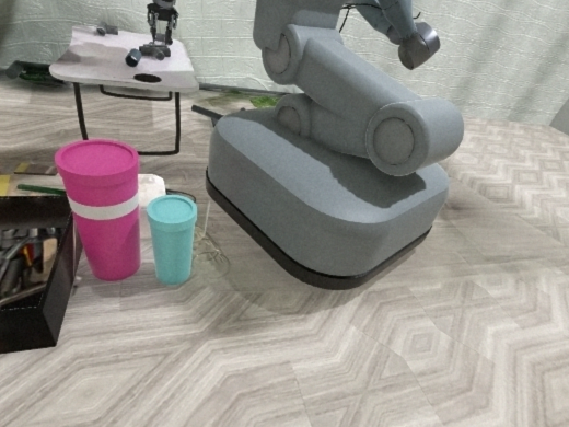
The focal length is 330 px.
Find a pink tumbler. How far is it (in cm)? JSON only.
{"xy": [116, 243], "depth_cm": 67.2}
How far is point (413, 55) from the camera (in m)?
1.037
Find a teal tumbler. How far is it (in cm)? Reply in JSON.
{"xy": [166, 244], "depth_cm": 67.8}
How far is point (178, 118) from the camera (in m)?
1.123
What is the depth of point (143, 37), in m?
1.362
